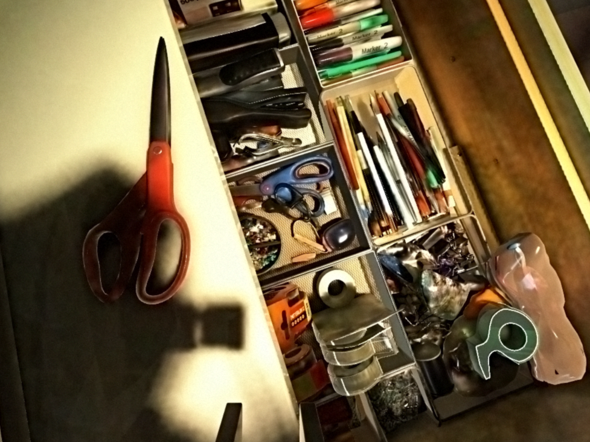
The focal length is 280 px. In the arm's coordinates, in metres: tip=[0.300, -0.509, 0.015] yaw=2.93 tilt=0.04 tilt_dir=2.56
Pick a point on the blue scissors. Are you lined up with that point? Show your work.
Blue scissors: pixel (283, 176)
Spot straight below the gripper: (270, 346)
Gap right in the image ≈ 0.019 m
Gap up in the image ≈ 0.159 m
Image right, in the arm's axes = (cos(yaw), sin(yaw)) = (cos(2.93), sin(2.93)) = (-0.978, 0.210)
Image up, in the arm's axes = (-sin(yaw), cos(yaw)) = (-0.210, -0.978)
Move = gap right × image right + gap up × image up = 0.019 × (-0.978, 0.210) + 0.159 × (-0.210, -0.978) = (-0.052, -0.152) m
Target = tip + move = (0.300, -0.509) + (-0.052, -0.152) = (0.248, -0.661) m
Length of the move = √((-0.052)² + (-0.152)²) = 0.161 m
Lined up (within 0.02 m)? 0.161 ≥ 0.02, so no
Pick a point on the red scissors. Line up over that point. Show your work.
Red scissors: pixel (155, 189)
Spot straight below the gripper: (270, 346)
Gap right in the image ≈ -0.086 m
Gap up in the image ≈ 0.116 m
Image right, in the arm's axes = (cos(yaw), sin(yaw)) = (cos(2.93), sin(2.93)) = (-0.978, 0.210)
Image up, in the arm's axes = (-sin(yaw), cos(yaw)) = (-0.210, -0.978)
Move = gap right × image right + gap up × image up = -0.086 × (-0.978, 0.210) + 0.116 × (-0.210, -0.978) = (0.060, -0.132) m
Target = tip + move = (0.300, -0.509) + (0.060, -0.132) = (0.360, -0.641) m
Length of the move = √(0.060² + (-0.132)²) = 0.145 m
Lined up before the move (within 0.02 m)? 0.145 ≥ 0.02, so no
